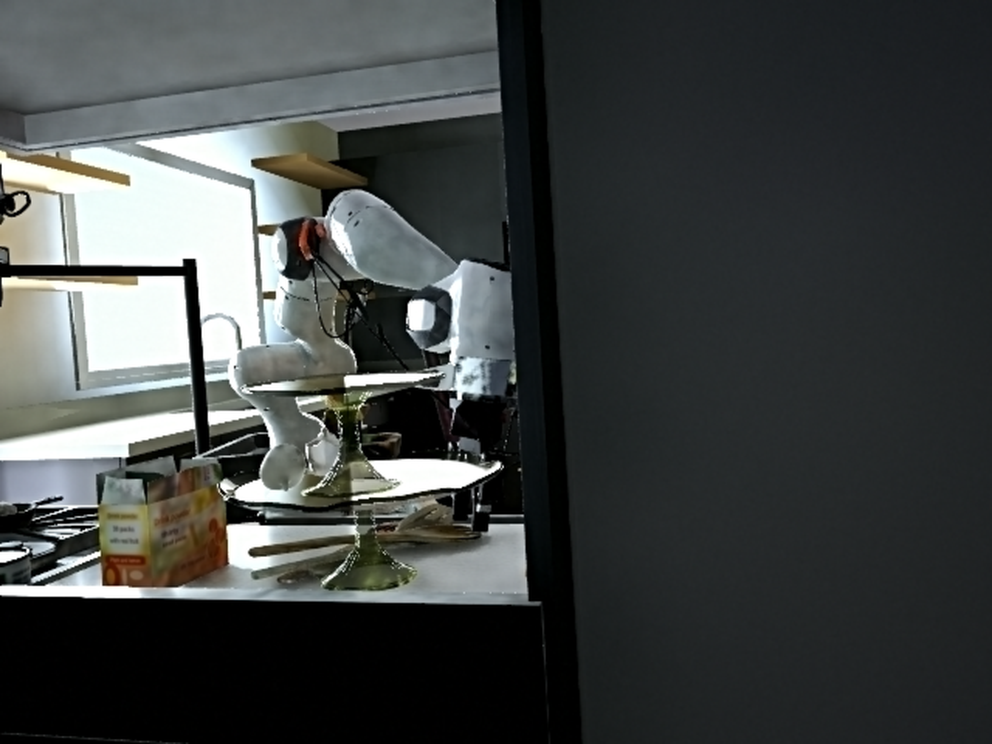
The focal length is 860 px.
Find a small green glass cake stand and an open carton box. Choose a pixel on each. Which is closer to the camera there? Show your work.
Small green glass cake stand: pixel (354, 479), depth ≈ 89.8 cm
Open carton box: pixel (189, 512), depth ≈ 100.5 cm
Compare the depths: 89.8 < 100.5
Answer: small green glass cake stand
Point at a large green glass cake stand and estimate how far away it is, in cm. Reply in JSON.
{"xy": [355, 572], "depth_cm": 94.0}
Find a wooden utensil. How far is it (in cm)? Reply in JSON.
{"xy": [414, 533], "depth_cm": 109.8}
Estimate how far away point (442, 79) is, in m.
0.817
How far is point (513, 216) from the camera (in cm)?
52.2
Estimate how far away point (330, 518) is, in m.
1.532
